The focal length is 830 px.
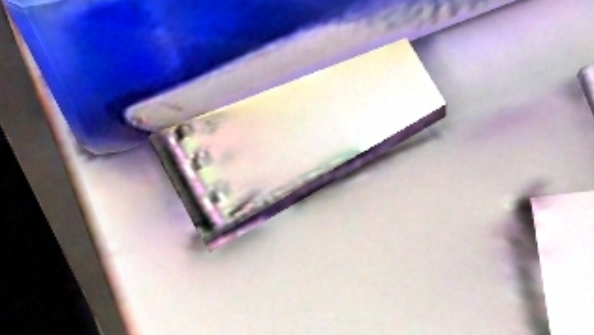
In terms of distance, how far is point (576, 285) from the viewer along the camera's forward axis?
21.9 centimetres

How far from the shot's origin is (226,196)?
25.6cm

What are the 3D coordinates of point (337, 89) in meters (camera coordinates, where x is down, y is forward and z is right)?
(-0.027, 0.290, 0.014)

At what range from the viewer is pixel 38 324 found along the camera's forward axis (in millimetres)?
796

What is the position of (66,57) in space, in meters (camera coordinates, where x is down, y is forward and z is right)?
(-0.034, 0.258, -0.072)

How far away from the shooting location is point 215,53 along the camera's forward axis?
0.280 metres

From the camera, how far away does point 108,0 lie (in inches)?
9.86

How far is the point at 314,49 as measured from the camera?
29.9 cm

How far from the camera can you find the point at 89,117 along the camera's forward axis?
0.908 ft

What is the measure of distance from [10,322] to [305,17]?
0.622m

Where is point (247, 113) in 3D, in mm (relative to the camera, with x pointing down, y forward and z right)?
(-18, 287, -17)

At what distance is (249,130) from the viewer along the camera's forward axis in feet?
0.916

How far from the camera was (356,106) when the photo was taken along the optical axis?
28.2 centimetres
